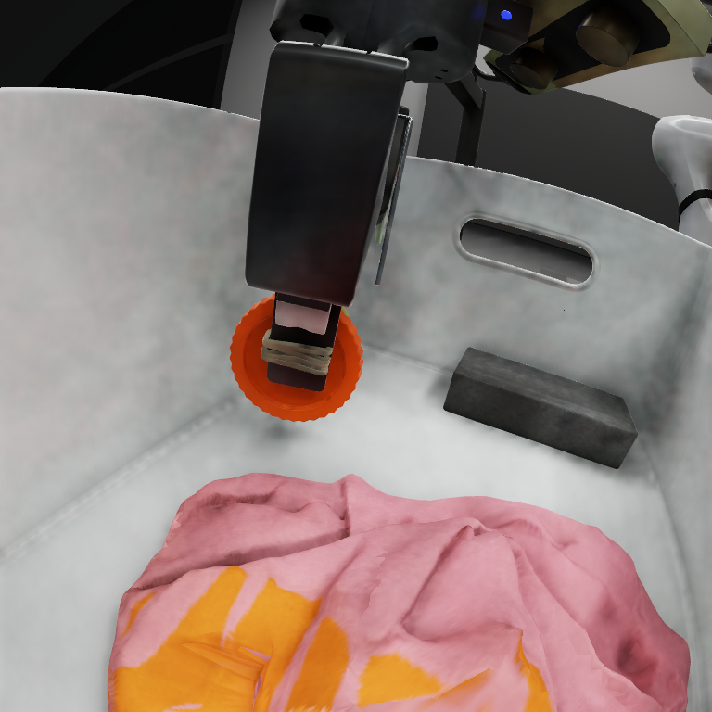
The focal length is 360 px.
### Order the spot at 385,701 and the board eraser seen at 612,434 by distance to the camera: which is closest?
the spot at 385,701

### Taking depth into account, what's the distance between the board eraser seen at 612,434 and the spot at 330,244?
20.3 centimeters

### the camera and the spot at 330,244 more than 5 centimeters apart? Return a boolean.
true

### how about the spot at 79,396, is it farther than 20 centimeters from the camera
Return a boolean.
false

### how far away is the spot at 186,581 from the camera in this shot
7.2 centimeters

